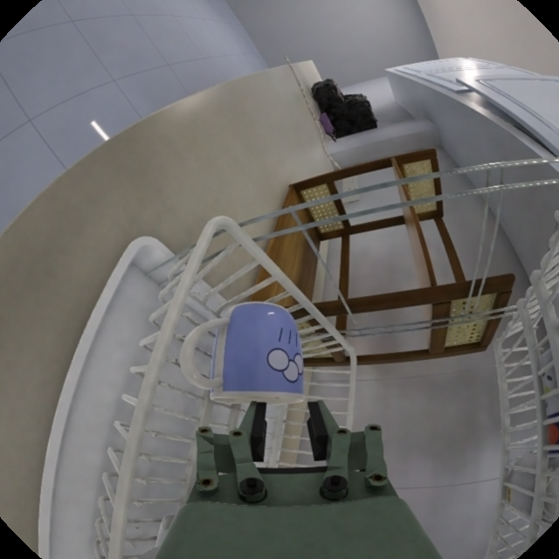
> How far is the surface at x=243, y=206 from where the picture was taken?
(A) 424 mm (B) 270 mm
A
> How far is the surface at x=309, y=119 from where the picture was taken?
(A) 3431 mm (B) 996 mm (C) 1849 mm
B
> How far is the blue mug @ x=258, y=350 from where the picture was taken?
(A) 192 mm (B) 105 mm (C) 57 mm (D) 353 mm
A
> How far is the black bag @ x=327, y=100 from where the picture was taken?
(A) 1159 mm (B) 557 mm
A
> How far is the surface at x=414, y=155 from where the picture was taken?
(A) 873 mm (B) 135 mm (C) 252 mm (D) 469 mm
D
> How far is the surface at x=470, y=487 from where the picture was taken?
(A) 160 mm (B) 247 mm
B
